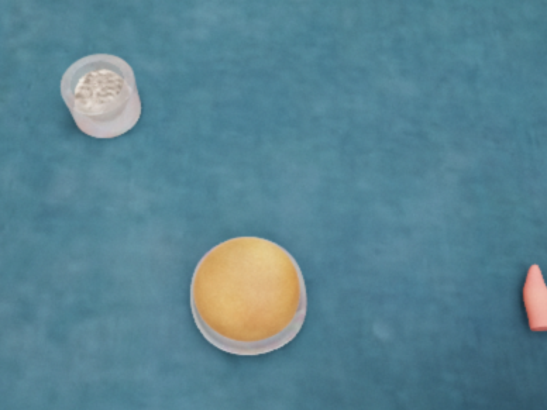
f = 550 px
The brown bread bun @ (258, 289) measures 7.4 cm across.
